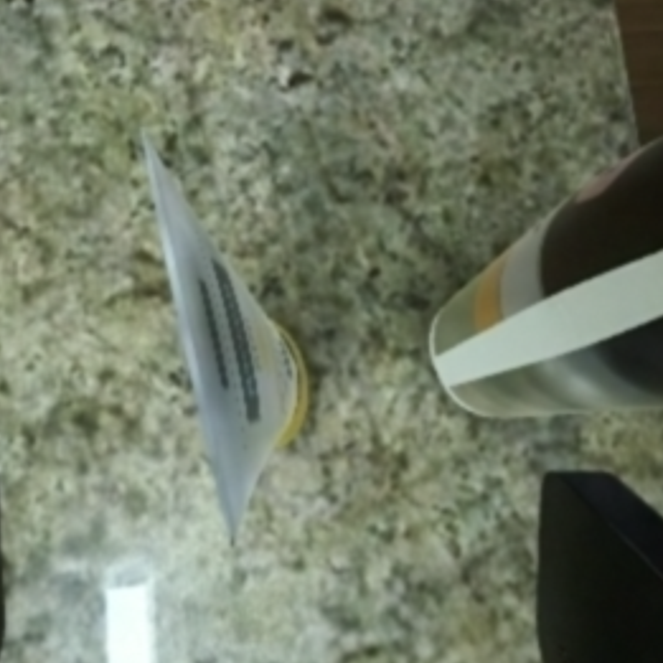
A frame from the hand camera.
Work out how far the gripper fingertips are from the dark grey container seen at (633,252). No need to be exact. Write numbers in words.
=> Three inches.
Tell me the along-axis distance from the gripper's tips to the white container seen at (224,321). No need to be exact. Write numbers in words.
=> Two inches.
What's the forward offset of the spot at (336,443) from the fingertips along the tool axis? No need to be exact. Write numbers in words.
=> Seven inches.
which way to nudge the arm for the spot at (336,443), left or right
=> Right.
